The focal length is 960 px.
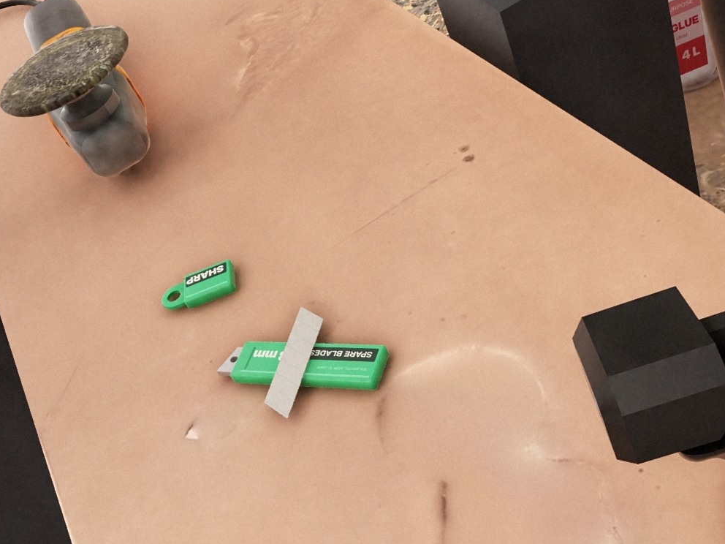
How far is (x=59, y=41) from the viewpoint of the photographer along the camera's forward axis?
2.376 feet

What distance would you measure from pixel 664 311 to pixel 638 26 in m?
0.533

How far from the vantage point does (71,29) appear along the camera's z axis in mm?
837

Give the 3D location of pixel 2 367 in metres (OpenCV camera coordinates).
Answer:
(-0.276, 0.073, 0.738)

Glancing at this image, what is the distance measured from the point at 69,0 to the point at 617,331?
2.452ft

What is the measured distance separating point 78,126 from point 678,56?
3.157 feet

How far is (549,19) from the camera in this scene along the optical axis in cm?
75.4

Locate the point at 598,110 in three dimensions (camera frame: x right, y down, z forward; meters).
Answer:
(0.202, -0.137, 0.825)

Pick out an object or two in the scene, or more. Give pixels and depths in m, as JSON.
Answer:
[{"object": "green blade case", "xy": [324, 368], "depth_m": 0.528}, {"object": "silver blade", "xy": [289, 371], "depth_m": 0.533}, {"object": "green cap", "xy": [196, 290], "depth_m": 0.614}]

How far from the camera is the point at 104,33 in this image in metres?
0.703

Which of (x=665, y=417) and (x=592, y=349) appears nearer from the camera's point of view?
(x=665, y=417)

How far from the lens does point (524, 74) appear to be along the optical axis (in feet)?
2.539

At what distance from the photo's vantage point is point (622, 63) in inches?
31.74

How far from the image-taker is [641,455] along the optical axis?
11.67 inches

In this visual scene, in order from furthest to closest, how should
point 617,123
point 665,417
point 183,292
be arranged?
point 617,123 → point 183,292 → point 665,417

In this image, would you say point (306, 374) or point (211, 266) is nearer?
point (306, 374)

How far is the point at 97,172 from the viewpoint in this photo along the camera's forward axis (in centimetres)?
71.6

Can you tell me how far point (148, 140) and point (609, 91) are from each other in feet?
1.260
